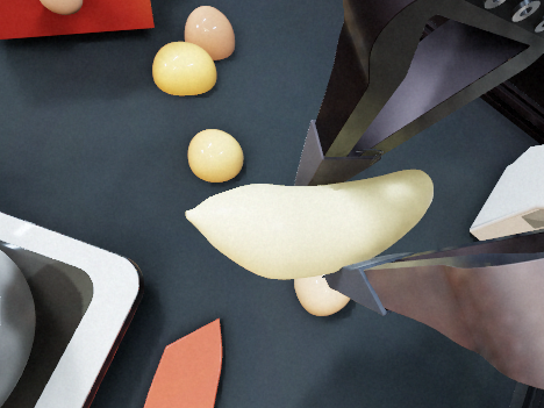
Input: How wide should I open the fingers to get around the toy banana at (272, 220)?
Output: To fit around the toy banana at (272, 220), the fingers should spread 2.7 centimeters.
